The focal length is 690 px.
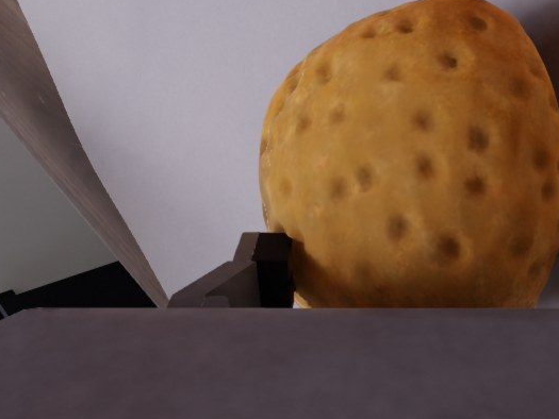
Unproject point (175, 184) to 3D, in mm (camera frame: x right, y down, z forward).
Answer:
(-56, -14, 394)

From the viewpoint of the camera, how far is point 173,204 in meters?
0.401

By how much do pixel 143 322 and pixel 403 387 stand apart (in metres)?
0.056

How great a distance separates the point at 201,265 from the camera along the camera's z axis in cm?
39.7

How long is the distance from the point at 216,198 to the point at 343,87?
0.656 ft

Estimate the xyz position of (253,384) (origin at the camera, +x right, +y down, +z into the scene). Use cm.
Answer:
(-0.4, 3.2, 13.1)

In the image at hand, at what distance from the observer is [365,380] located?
12.9 centimetres

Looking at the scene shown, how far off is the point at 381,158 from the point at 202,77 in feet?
0.667

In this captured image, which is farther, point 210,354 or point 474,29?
point 474,29

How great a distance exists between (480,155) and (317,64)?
5.7cm

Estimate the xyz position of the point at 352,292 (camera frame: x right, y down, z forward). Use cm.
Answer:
(1.9, 2.1, 17.4)

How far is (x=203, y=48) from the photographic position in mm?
348

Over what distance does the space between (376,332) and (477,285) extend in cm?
3.8

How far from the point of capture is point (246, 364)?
0.445 feet

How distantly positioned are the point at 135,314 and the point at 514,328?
0.079 m

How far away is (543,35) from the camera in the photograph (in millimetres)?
209

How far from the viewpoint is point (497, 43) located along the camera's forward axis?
0.550ft

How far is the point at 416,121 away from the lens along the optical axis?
6.51 inches

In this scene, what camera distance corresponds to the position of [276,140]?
19.9 cm
